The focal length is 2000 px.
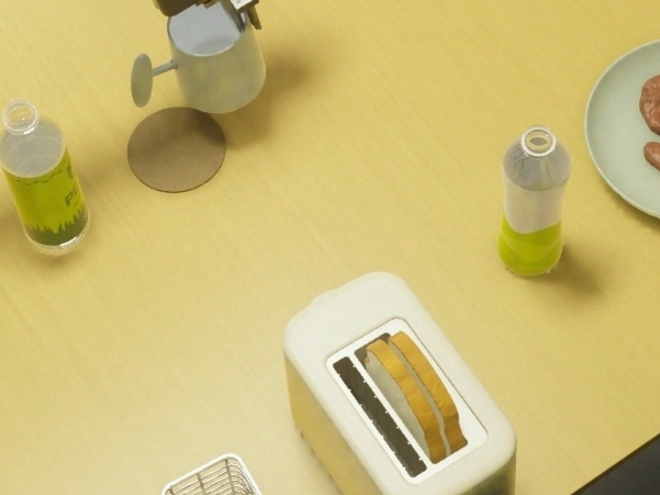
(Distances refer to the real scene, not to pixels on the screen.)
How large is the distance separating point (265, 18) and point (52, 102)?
243mm

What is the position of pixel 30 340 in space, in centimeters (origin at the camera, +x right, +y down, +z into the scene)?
(-29.4, 9.2, 196.2)

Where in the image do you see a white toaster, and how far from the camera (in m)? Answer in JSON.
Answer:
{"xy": [328, 362], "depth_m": 1.751}

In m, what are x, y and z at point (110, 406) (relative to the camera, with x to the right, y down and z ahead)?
(-0.211, 0.153, 1.924)

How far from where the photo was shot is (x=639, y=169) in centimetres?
201.3

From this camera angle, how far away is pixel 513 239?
1919 mm

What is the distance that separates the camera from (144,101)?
6.486ft

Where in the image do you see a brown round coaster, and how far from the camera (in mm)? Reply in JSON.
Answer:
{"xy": [164, 161], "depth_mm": 2046}

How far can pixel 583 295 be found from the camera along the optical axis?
195.6 cm

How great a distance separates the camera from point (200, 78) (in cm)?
195.0

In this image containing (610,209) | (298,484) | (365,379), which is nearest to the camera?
(365,379)

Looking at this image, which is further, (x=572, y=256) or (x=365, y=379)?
(x=572, y=256)

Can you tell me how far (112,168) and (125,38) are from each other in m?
0.159

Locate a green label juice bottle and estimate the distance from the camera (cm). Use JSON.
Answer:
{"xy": [66, 214], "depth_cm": 195.3}

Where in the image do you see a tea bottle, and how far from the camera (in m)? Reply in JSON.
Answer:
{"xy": [544, 190], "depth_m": 1.816}

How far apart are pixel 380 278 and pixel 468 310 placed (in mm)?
195

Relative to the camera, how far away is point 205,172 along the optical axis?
2.038 m

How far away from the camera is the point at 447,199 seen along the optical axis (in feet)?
6.608

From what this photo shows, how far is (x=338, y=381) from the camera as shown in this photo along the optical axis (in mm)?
1742

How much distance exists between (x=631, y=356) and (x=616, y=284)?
78 millimetres

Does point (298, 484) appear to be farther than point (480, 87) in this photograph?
No
